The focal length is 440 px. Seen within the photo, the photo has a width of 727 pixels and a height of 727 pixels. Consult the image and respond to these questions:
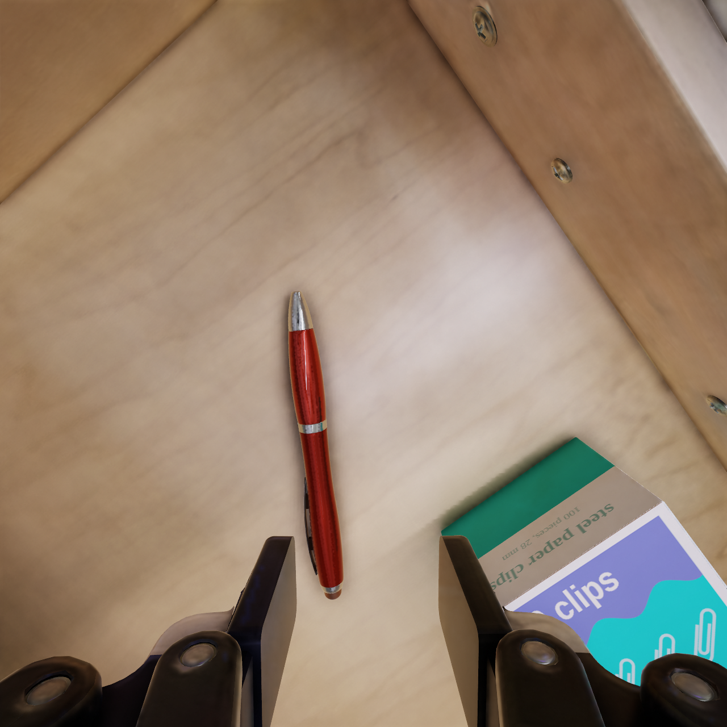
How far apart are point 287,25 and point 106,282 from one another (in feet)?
0.40

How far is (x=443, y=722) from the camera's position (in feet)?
0.70

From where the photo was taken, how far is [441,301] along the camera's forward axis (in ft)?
0.59

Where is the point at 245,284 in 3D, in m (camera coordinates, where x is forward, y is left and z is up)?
(0.179, 0.048, 0.032)

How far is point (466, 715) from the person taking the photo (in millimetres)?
81

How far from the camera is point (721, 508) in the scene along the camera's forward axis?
0.631 ft

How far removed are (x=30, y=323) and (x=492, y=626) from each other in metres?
0.20

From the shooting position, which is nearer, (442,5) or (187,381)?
(442,5)

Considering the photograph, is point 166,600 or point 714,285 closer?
point 714,285

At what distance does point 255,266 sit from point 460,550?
0.13 m

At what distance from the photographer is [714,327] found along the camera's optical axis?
0.13 m

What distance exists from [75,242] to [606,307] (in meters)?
0.22

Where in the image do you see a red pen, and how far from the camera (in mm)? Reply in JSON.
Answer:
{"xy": [323, 486], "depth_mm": 181}

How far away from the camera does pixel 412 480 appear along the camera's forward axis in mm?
193

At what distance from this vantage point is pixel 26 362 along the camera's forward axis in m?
0.19

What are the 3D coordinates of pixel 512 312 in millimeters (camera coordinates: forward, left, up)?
(179, -61, 21)

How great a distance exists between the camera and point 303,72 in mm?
165

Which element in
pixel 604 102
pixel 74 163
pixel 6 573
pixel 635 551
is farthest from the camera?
pixel 6 573
